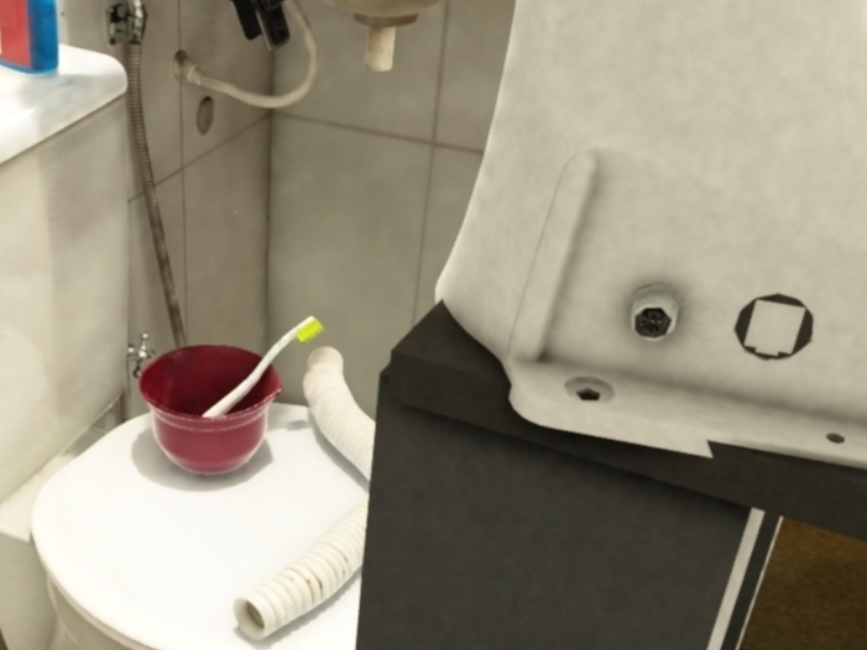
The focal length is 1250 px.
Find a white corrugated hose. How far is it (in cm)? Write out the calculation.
Location: (344, 543)
Opposite edges: (299, 554), (331, 594)
Apparent size = √((331 - 299)² + (594 - 554)²) = 51 px
Actual size ≈ 4.2 cm
Depth = focal length × actual size / apparent size = 1250 × 4.2 / 51 = 102.9 cm
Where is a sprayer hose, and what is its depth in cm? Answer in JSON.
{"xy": [132, 71], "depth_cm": 141.3}
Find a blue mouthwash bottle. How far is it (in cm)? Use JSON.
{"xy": [30, 37], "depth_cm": 111.3}
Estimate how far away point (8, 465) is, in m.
1.199
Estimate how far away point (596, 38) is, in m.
0.386
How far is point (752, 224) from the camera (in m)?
0.385
